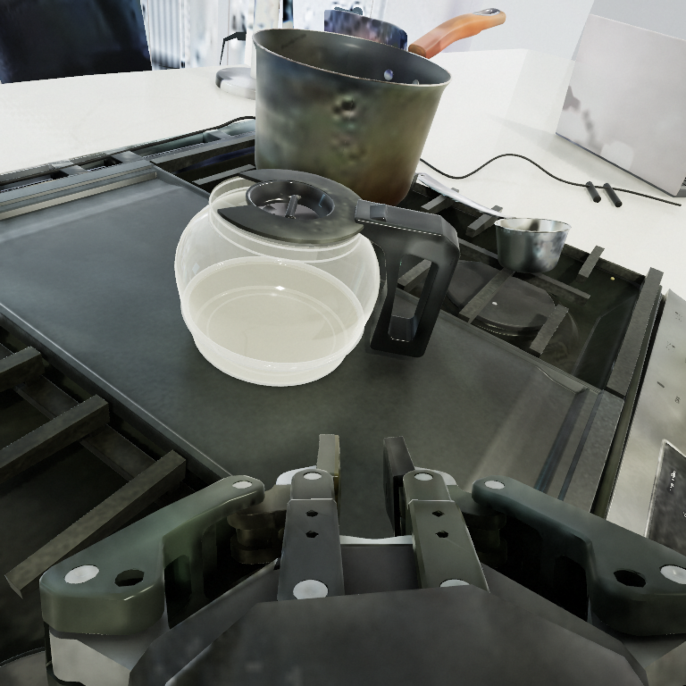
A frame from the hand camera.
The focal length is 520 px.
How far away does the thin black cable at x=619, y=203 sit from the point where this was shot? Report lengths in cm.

76.7 centimeters from the camera.

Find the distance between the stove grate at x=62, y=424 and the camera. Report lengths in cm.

26.5 centimeters, roughly.

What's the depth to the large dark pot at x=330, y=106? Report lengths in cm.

About 44.3 centimeters from the camera.

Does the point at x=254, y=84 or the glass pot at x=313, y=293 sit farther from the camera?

The point at x=254, y=84, it's more distant.

